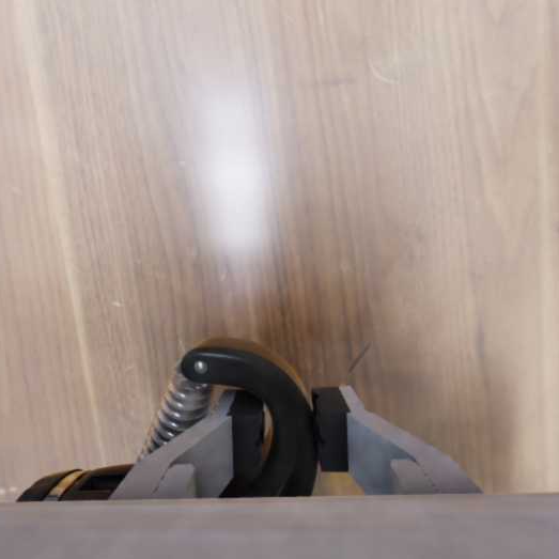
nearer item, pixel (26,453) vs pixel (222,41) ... pixel (222,41)
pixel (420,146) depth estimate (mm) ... 115
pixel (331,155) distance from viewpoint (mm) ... 116
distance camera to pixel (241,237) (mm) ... 122
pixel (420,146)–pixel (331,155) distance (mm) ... 50
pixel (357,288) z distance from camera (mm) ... 125
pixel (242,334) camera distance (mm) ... 129
